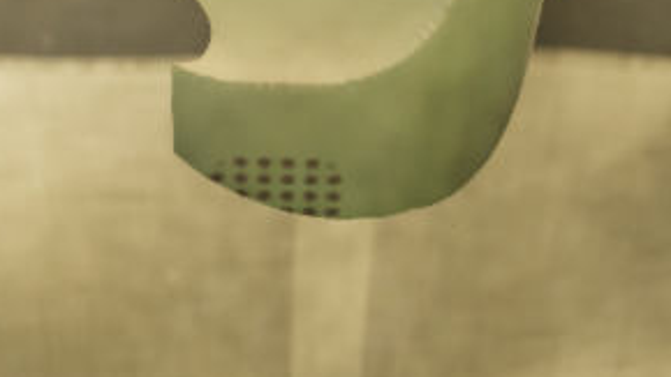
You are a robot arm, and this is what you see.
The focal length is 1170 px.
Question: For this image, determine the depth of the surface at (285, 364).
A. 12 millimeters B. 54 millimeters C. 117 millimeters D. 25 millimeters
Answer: C

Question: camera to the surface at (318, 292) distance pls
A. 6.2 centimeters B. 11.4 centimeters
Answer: B

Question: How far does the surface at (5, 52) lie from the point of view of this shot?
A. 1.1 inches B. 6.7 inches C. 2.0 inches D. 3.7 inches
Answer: D

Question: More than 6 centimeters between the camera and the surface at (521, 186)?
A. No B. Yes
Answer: B

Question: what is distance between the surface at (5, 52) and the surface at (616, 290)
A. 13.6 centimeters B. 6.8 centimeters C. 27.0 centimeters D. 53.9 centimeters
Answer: B

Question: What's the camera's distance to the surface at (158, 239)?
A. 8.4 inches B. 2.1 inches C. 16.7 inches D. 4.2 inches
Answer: D

